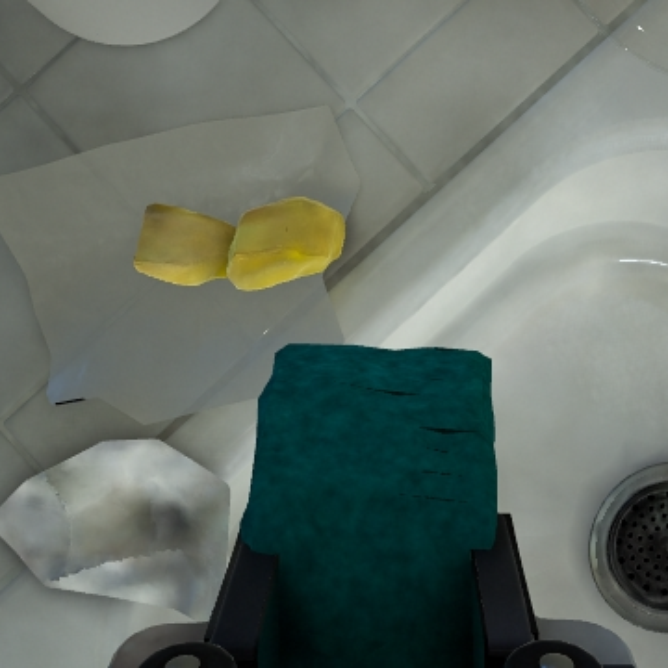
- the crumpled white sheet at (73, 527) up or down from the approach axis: Down
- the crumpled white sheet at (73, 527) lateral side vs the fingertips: Left
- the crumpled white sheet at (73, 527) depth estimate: 43 centimeters
